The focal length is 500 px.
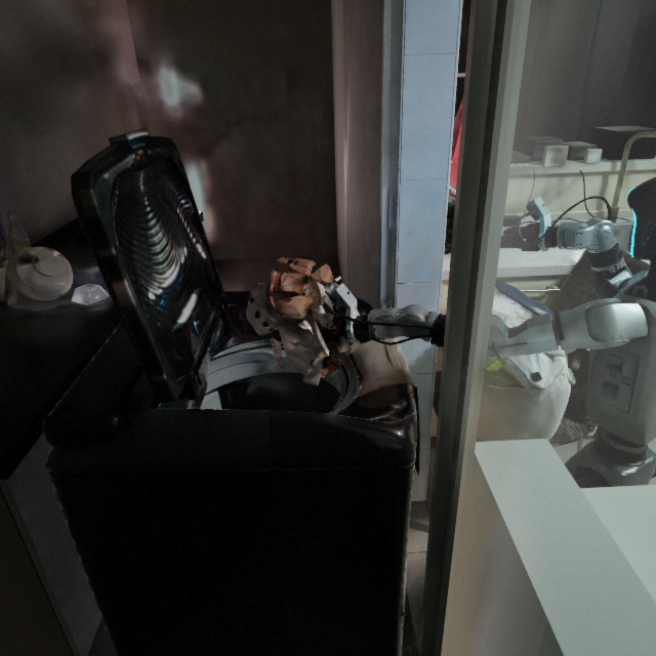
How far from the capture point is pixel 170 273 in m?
0.998

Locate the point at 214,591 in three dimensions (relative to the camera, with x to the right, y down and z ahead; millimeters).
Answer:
(-228, 531, 1002)

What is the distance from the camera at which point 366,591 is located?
1.018m

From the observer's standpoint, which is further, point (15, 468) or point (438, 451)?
point (15, 468)

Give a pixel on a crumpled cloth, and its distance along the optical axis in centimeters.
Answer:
(286, 310), 97.0 centimeters

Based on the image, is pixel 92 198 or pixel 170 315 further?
pixel 170 315

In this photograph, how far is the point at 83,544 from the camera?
0.932 m

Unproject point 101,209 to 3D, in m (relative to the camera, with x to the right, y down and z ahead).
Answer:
(-0.326, -0.171, 0.720)

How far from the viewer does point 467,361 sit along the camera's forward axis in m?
0.700

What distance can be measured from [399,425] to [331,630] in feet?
1.740

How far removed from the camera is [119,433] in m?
0.850

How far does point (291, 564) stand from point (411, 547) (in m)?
0.861

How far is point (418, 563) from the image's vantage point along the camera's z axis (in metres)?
1.647

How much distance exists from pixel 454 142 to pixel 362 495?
3.392ft

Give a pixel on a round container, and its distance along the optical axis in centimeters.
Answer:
(40, 283), 171.1 centimeters

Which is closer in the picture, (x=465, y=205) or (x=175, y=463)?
(x=465, y=205)

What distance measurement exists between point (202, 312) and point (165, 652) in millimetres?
745

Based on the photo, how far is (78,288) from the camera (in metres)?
1.764

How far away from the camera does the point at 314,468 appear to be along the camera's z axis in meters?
0.864
